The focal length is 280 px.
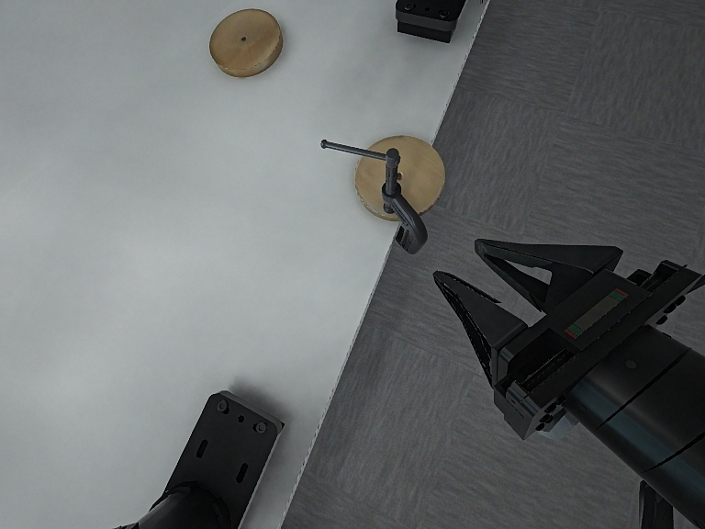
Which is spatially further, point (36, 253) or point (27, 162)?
point (27, 162)

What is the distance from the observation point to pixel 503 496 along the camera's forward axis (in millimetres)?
827

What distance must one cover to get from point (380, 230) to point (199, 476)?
265 millimetres

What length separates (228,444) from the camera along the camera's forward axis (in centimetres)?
23.1

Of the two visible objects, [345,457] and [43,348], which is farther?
[345,457]

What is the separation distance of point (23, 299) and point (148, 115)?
0.26 m

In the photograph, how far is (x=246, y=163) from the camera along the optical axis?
0.32 metres

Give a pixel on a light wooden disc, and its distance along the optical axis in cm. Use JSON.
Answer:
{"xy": [252, 48], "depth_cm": 33.5}

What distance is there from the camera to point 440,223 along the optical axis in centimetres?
101.2

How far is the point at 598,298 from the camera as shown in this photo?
13.0 centimetres

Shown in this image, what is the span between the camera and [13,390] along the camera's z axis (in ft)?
0.97

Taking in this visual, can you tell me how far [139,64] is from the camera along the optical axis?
0.37m

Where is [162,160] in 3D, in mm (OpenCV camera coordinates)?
(-226, -124, 331)

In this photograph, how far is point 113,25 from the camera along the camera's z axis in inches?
15.19

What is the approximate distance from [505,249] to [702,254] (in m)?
1.25

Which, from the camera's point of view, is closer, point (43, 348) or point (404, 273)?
point (43, 348)

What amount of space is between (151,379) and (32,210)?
268mm

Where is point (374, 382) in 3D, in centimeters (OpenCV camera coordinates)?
(7.5, 39.5, 93.1)
